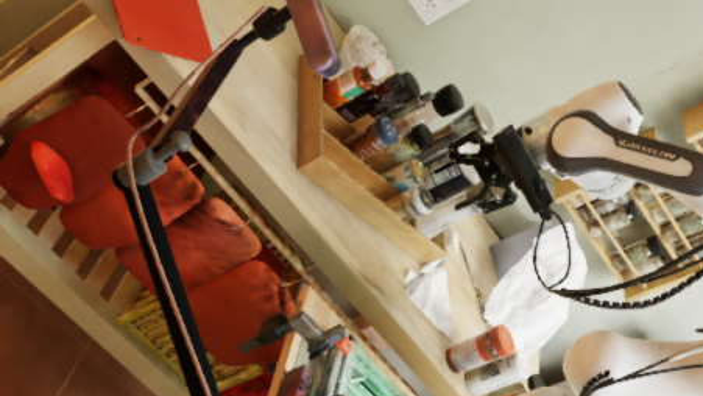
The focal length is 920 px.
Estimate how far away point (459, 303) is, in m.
1.783
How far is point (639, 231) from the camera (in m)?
2.026
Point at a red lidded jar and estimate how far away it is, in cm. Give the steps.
Pixel: (459, 360)
Edges: (465, 339), (476, 367)
Apparent size = sqrt((476 - 465)^2 + (367 - 339)^2) = 30 px
Real size: about 5.2 cm
Depth = focal length * real size / apparent size = 920 * 5.2 / 30 = 159.5 cm
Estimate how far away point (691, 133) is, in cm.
176.0
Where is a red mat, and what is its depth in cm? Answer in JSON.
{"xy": [172, 14], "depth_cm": 135.9}
